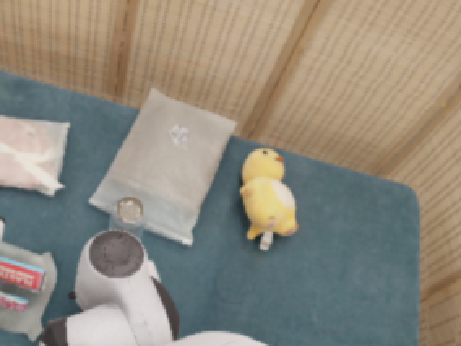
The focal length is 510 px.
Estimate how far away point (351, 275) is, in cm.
112.8
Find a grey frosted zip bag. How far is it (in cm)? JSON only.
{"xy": [182, 148], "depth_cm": 120.3}
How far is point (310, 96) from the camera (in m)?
1.562
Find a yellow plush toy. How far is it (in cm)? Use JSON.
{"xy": [276, 211], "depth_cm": 106.3}
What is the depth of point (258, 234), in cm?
114.2
